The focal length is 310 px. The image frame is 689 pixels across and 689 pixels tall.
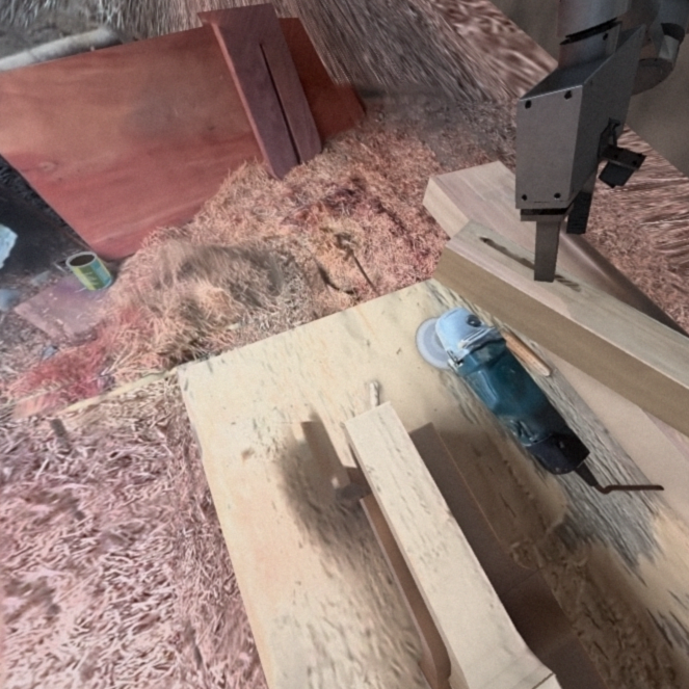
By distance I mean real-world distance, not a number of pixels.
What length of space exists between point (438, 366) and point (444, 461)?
6.40 inches

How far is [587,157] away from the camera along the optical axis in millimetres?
260

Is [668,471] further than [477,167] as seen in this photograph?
No

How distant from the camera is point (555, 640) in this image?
0.25 metres

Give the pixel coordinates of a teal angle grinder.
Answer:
[514,385]

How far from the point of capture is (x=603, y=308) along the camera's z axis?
37.3 centimetres

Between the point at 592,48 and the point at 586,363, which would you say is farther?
the point at 586,363

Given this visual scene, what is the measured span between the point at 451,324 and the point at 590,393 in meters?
0.25

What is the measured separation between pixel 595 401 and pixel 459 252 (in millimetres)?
305

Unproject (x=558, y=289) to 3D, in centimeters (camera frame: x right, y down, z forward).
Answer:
(28.9, -7.1, 38.8)

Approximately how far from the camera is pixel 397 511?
26.5 centimetres

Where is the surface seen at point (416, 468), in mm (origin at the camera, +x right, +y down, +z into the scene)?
(75, 120, 282)

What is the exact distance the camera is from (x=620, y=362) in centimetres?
35.3

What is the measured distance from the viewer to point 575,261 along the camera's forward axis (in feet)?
1.66

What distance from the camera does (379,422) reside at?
0.30 metres

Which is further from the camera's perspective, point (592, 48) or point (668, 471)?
point (668, 471)

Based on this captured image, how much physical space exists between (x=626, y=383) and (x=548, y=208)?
0.866 feet

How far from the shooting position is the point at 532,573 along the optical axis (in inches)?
11.03
